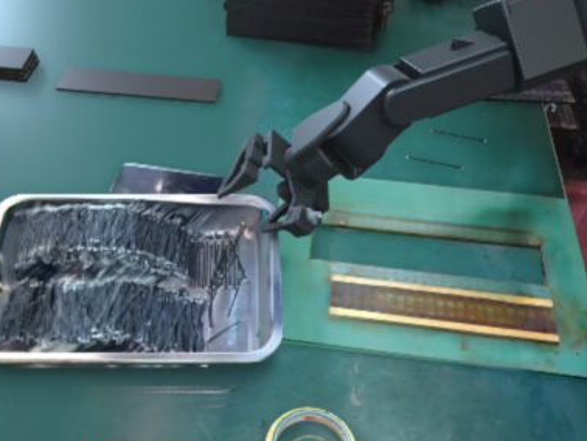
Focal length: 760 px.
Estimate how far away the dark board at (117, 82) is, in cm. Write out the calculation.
Actual span ≈ 26.8 cm
Endpoints: (60, 78), (217, 91)
Apparent span = √((217 - 60)² + (91 - 78)²) = 158 px
Distance from the camera = focal length · actual span / apparent span = 760 · 26.8 / 158 = 128.9 cm
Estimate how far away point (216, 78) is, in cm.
129.9
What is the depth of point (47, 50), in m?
1.365
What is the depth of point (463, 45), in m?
0.842
